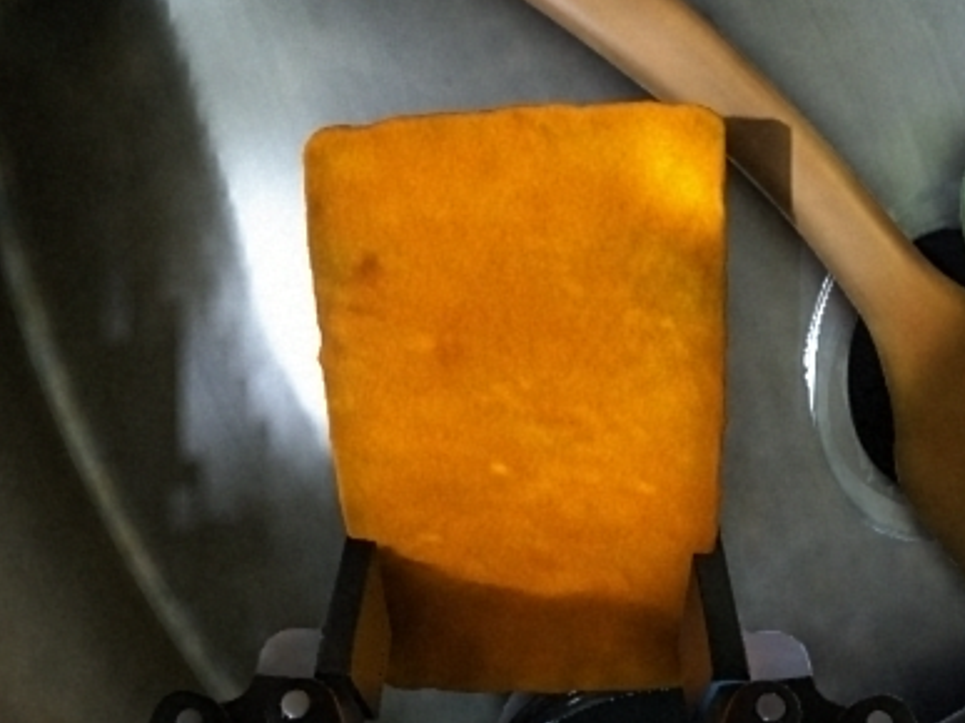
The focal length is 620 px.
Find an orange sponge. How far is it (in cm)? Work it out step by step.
Position in the image: (587, 464)
Edge pixels: (327, 407), (725, 392)
Size in the image = √((725 − 327)² + (407 − 392)²) = 398 px
Physical size ≈ 7.0 cm
Depth = focal length × physical size ÷ size in the image = 620 × 7.0 ÷ 398 = 10.9 cm
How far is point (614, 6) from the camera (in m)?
0.133
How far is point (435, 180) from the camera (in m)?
0.096
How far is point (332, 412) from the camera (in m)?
0.107
